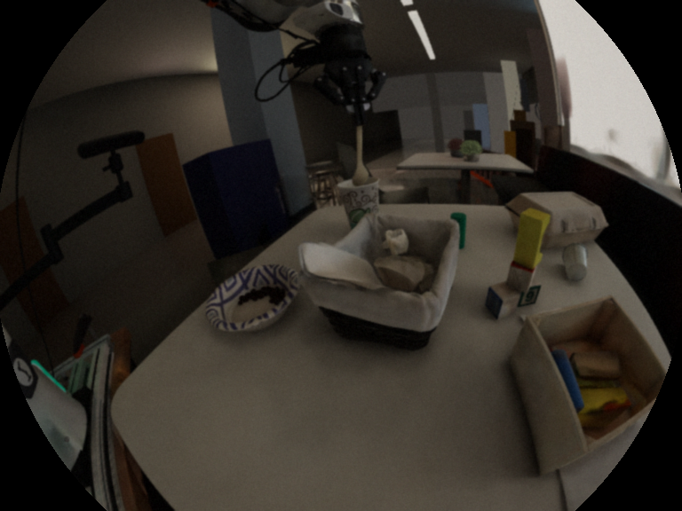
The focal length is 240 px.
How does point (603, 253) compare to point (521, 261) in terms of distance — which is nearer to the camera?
point (521, 261)

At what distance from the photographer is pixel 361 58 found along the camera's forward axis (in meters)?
0.301

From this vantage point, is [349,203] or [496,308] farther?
[349,203]

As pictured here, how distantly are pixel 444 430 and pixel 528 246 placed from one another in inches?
8.20

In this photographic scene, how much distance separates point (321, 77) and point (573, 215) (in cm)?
50.1

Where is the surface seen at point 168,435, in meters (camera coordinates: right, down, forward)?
(-0.192, 0.200, 0.161)

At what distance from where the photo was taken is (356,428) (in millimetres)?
171

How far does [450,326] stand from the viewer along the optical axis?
0.254 meters

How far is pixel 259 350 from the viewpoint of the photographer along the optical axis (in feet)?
0.895

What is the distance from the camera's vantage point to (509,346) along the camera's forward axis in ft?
0.669

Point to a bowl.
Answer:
(250, 318)

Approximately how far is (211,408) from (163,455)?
0.287 ft

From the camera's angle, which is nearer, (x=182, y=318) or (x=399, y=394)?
(x=399, y=394)

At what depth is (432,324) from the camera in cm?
18.9

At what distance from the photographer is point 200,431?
17.2 centimetres

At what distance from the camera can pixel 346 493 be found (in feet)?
0.388

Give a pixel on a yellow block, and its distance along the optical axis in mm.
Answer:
[532,256], 207 mm

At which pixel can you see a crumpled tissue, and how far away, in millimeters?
(392, 269), 308 millimeters

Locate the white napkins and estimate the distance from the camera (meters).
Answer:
(352, 267), 0.281 meters

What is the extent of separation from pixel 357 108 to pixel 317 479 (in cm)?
47.0

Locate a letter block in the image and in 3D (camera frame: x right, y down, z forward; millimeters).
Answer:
[499,297], at (184, 49, 232)

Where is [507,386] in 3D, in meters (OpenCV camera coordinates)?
(0.160, 0.126, 0.166)
